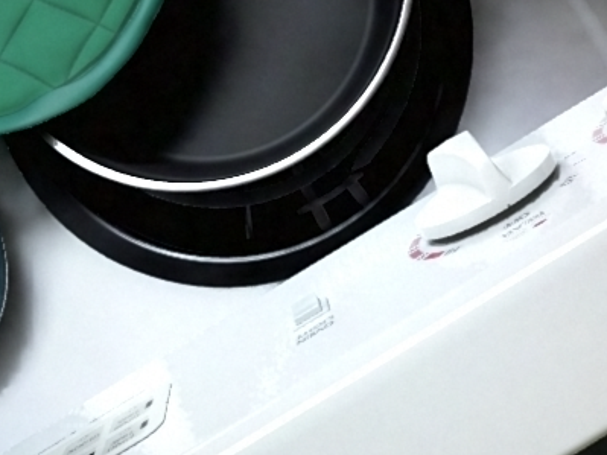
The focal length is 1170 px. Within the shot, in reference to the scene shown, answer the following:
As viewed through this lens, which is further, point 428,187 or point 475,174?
point 428,187

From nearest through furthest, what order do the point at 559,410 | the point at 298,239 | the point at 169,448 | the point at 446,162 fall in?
the point at 559,410 → the point at 169,448 → the point at 446,162 → the point at 298,239

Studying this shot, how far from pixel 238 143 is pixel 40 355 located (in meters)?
0.144

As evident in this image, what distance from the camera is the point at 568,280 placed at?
1.041 ft

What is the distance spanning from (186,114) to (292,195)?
67 millimetres

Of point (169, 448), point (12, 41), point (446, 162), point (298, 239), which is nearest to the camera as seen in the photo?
point (169, 448)

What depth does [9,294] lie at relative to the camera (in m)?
0.592

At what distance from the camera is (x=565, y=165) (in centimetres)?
38.0

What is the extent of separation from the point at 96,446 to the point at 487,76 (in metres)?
0.285

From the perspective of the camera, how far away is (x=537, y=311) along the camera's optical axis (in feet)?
1.041

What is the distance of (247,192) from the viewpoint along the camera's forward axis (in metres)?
0.569

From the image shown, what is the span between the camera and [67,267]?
590 millimetres

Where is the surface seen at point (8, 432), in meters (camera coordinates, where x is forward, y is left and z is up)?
(0.584, 0.145, -0.101)

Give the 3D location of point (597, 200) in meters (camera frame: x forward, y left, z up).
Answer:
(0.326, -0.083, 0.008)

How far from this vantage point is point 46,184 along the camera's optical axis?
1.943ft

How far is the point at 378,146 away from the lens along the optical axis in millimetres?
563

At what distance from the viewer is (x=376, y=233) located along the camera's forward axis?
0.441m

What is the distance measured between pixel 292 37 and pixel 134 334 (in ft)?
0.544

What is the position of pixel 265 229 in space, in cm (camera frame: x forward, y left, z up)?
(58.8, 1.9, -0.1)

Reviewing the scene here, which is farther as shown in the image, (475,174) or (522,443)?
(475,174)

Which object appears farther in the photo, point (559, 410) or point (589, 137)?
point (589, 137)

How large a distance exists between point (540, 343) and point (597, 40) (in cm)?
29.3

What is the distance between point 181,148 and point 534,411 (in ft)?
0.984
